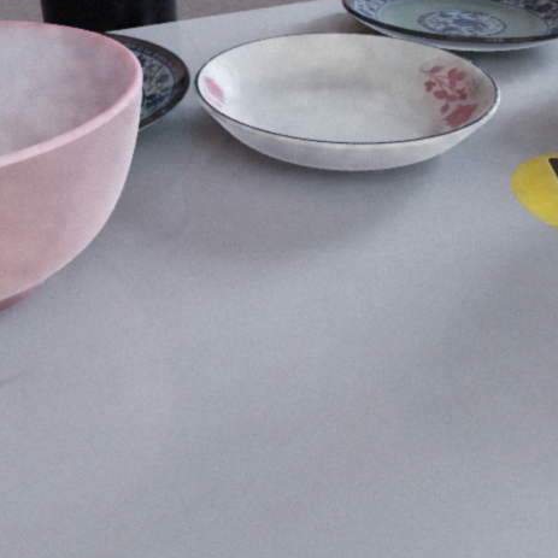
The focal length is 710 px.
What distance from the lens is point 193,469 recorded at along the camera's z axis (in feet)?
0.715

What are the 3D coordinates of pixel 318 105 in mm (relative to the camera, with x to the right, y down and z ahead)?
(24, -106, 419)

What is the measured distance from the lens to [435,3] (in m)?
0.602

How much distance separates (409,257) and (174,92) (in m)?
0.179

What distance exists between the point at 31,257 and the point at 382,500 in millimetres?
130

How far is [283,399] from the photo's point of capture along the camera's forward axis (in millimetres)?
239

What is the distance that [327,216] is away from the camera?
1.078 ft

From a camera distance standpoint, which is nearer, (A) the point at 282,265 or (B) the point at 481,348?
(B) the point at 481,348

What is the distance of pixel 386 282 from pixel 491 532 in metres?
0.110

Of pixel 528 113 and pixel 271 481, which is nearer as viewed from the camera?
pixel 271 481

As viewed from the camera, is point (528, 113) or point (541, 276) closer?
point (541, 276)

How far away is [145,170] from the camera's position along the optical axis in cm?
36.4

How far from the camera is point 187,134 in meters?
0.399

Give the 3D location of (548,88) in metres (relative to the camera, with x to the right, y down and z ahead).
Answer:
(0.182, -0.128, 0.459)

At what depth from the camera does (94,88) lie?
0.976 ft

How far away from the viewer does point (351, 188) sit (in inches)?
13.76

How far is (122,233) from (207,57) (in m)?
0.236
